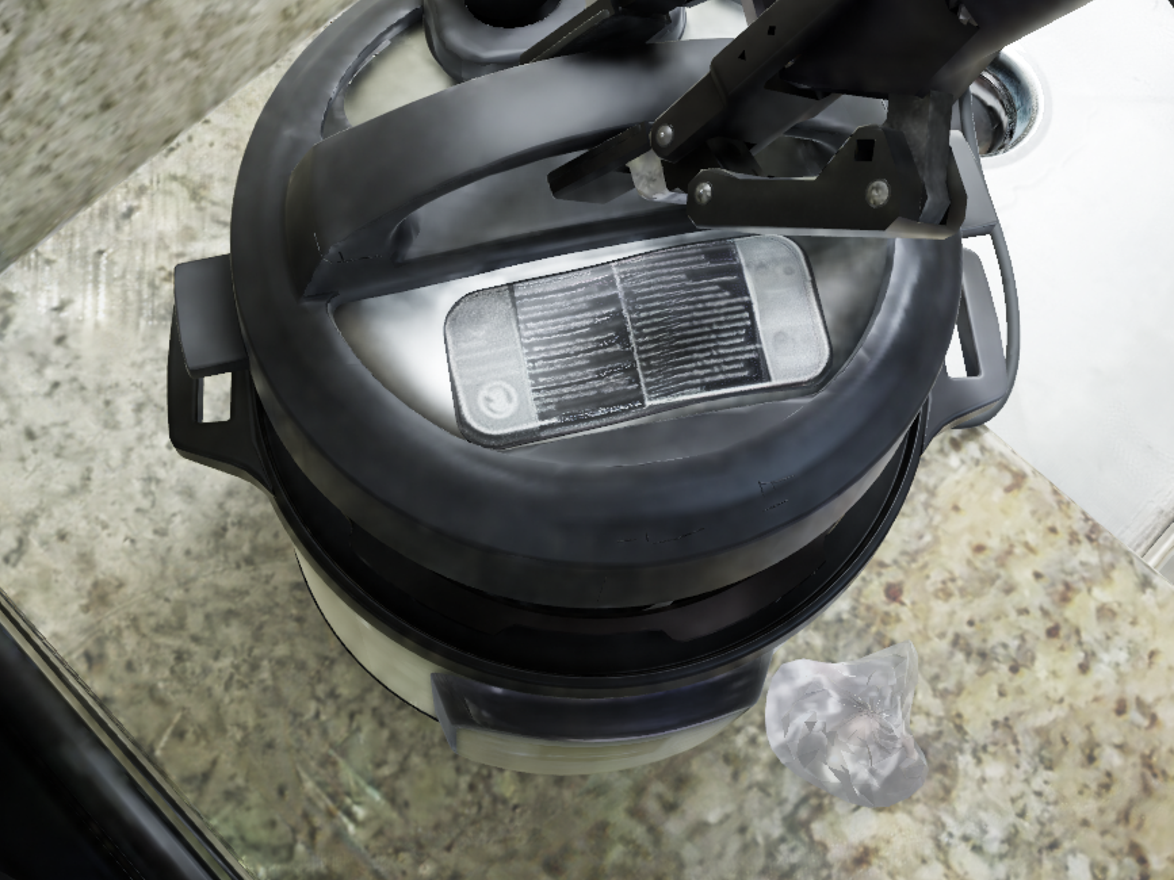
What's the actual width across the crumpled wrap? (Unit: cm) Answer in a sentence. That'd be about 6 centimeters.
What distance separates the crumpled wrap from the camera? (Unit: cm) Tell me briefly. Around 61 centimeters.
